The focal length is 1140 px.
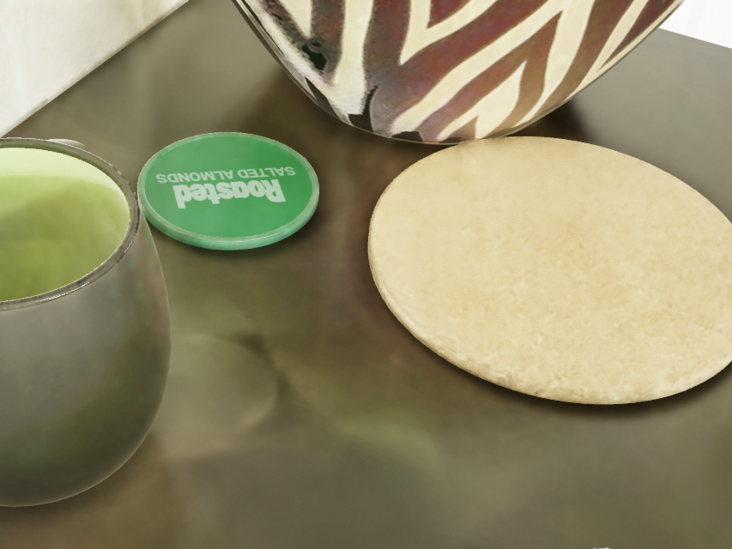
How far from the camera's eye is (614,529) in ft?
1.40

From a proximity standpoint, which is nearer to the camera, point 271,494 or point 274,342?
point 271,494

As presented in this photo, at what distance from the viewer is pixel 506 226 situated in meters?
0.54

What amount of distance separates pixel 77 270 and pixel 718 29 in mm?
1130

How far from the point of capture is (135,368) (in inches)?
14.76

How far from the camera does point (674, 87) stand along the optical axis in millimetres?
669

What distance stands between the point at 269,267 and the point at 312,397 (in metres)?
0.08

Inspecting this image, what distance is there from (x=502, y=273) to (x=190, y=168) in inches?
6.46

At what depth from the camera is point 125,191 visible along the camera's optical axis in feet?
1.25

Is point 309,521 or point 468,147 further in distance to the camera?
point 468,147

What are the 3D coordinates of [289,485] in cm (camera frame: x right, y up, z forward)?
(-2.9, -7.9, 43.0)

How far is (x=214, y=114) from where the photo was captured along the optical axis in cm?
61.1

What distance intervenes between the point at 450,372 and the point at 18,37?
0.28m

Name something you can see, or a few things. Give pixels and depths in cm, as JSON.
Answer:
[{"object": "green lid", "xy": [227, 175], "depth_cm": 56.3}, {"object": "round cork board", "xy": [601, 271], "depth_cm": 52.4}]

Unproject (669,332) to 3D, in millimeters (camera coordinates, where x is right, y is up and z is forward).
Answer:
(132, -25, 497)

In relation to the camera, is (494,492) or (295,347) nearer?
(494,492)

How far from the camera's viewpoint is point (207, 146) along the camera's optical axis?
1.901ft

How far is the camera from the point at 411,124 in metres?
0.57
